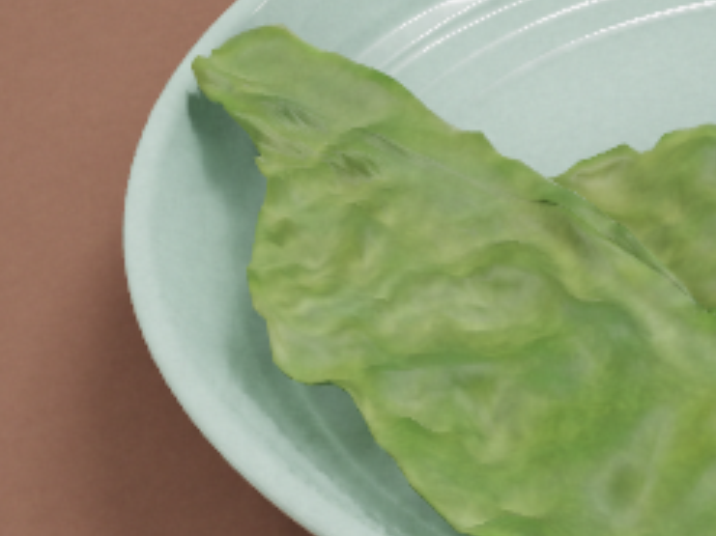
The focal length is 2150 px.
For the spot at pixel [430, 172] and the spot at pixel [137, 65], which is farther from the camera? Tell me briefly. The spot at pixel [137, 65], it's more distant.
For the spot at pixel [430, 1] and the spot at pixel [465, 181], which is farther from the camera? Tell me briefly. The spot at pixel [430, 1], it's more distant.
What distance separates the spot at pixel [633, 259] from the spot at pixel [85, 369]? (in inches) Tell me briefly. Approximately 3.2in.
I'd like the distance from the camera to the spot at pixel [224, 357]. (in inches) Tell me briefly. Depth: 10.9in.
